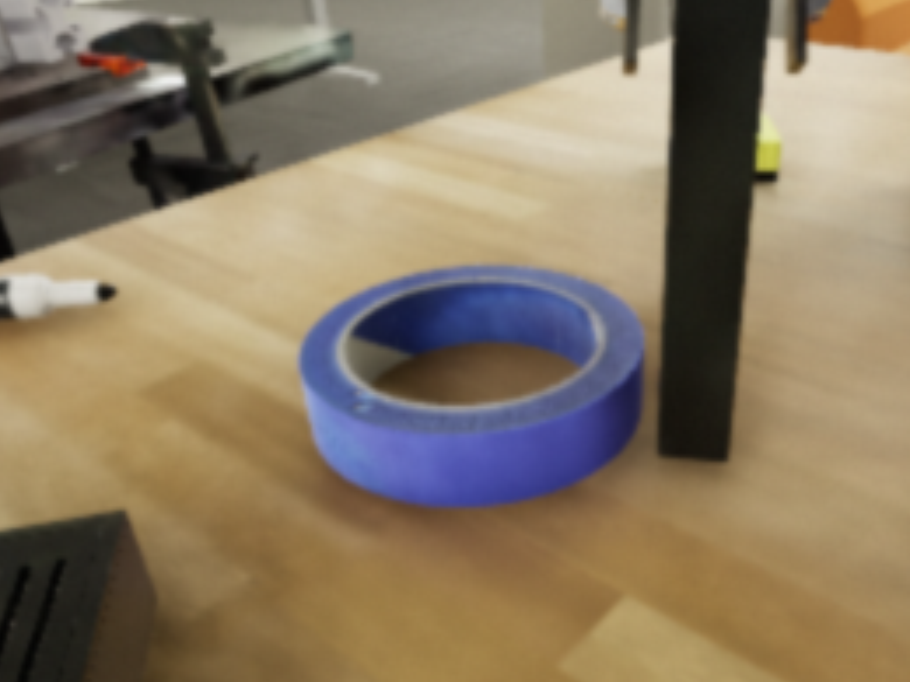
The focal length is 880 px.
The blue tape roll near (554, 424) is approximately 0.095 metres in width.
